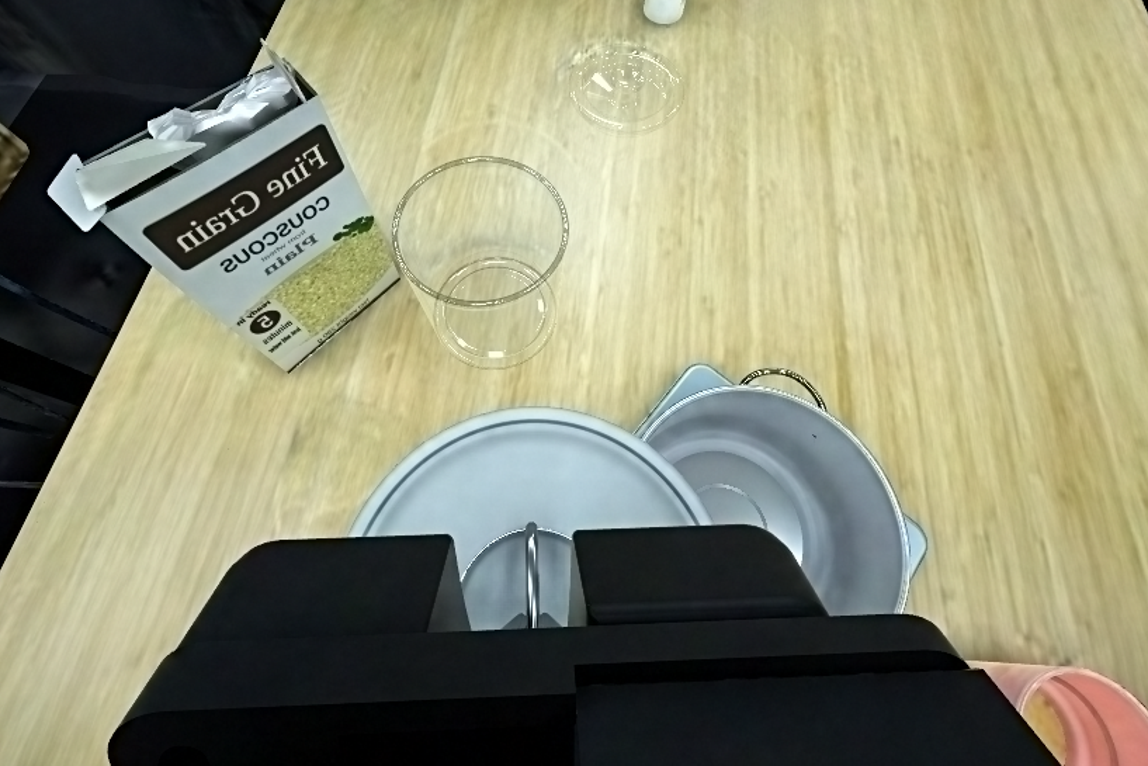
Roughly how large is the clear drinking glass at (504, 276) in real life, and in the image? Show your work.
True size ~ 12.0 cm
Edges: (443, 164), (543, 348)
Size in pixels = sqrt((543 - 443)**2 + (348 - 164)**2) = 209 px
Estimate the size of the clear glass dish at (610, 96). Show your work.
True size ~ 8.8 cm
Edges: (567, 90), (684, 90)
Size in pixels = 684 - 567 = 117 px
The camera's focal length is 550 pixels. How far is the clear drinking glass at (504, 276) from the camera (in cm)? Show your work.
Distance from the camera = focal length * true size / size in pixels = 550 * 12.0 / 209 = 31.6 cm
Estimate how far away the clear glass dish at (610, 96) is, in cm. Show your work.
Distance from the camera = focal length * true size / size in pixels = 550 * 8.8 / 117 = 41.4 cm
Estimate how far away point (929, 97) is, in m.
0.444
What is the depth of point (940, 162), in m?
0.417
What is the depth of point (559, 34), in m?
0.467
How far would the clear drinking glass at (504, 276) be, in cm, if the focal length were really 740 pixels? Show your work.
Distance from the camera = focal length * true size / size in pixels = 740 * 12.0 / 209 = 42.5 cm
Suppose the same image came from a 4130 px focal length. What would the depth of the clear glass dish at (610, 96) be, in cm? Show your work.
Distance from the camera = focal length * true size / size in pixels = 4130 * 8.8 / 117 = 310.6 cm
